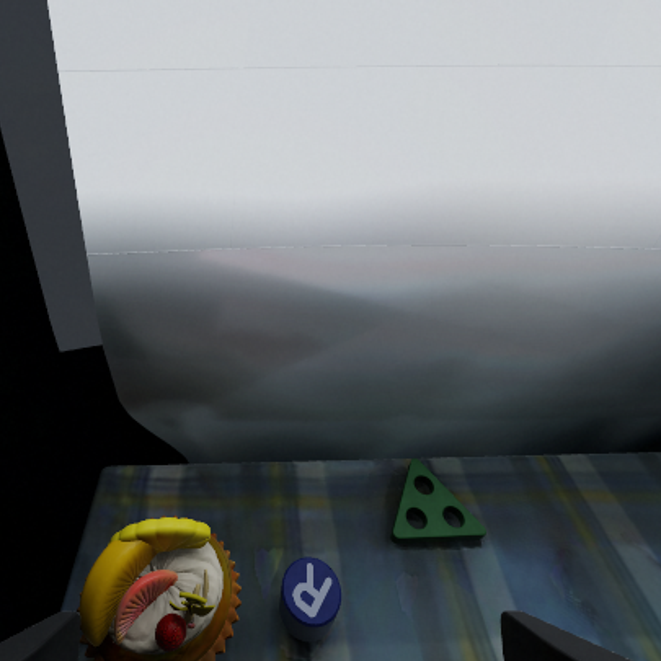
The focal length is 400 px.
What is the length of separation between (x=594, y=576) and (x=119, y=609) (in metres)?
0.248

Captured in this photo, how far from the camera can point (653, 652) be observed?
0.239m

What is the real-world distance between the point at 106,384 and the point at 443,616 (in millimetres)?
389

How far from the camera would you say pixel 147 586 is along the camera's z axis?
157 millimetres

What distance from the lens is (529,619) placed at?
3.56 inches

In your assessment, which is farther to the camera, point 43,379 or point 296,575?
point 43,379

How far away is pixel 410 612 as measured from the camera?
22.8 centimetres

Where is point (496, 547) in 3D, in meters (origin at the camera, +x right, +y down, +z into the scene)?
(0.088, 0.121, 0.261)

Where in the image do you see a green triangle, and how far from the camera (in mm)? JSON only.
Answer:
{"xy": [433, 519], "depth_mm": 257}

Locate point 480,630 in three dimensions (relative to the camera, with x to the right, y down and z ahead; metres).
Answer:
(0.068, 0.148, 0.230)

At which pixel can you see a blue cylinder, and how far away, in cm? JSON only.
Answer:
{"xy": [314, 594], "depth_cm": 19.8}

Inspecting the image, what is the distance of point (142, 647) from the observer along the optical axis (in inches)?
6.11

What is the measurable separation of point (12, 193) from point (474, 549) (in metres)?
0.397

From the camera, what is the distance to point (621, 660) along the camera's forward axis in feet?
0.252

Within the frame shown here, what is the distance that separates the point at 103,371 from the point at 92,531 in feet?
0.802

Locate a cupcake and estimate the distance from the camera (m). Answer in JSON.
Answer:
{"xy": [191, 590], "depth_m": 0.168}

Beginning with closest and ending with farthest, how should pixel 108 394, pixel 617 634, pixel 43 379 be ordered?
pixel 617 634 < pixel 43 379 < pixel 108 394

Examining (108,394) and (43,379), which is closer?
(43,379)

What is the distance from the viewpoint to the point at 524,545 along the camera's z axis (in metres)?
0.265

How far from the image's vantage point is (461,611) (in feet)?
0.767
